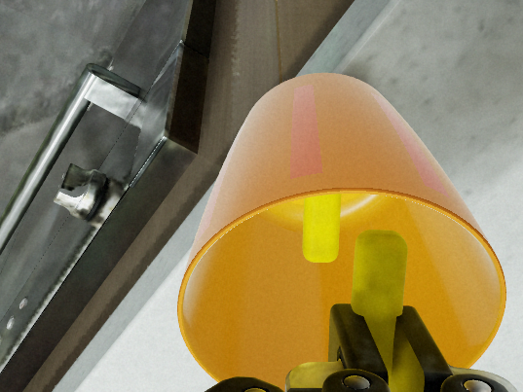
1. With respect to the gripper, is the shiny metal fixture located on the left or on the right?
Left
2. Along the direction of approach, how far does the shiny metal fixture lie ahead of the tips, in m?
0.310 meters
